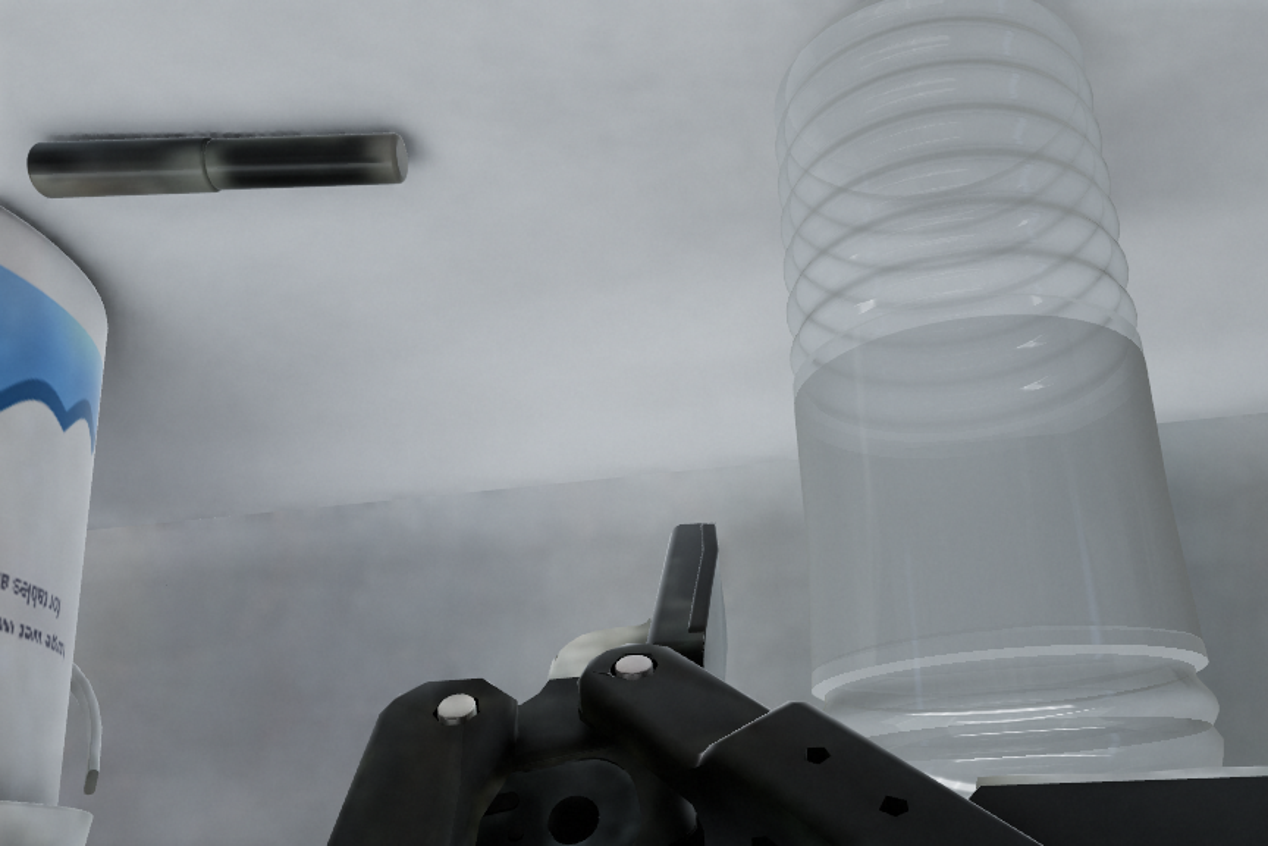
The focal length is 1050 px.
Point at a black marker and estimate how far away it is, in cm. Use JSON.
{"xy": [113, 174], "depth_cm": 23.2}
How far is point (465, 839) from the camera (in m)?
0.093
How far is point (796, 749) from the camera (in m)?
0.092
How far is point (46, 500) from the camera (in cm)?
25.6
